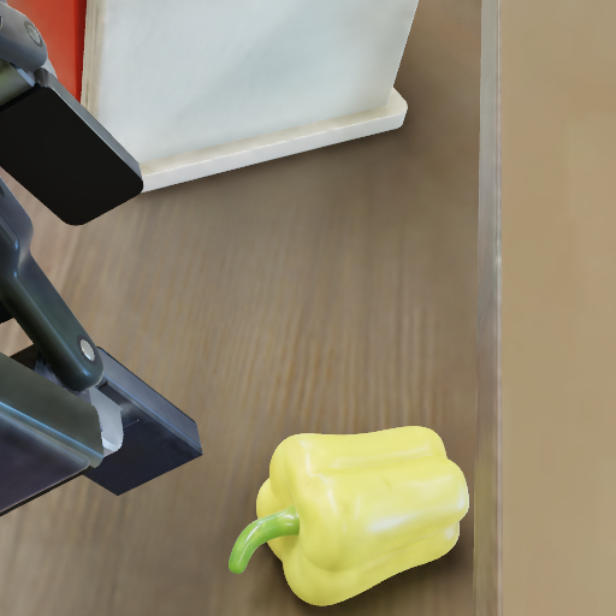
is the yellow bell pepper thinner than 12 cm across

yes

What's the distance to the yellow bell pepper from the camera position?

approximately 34.9 cm

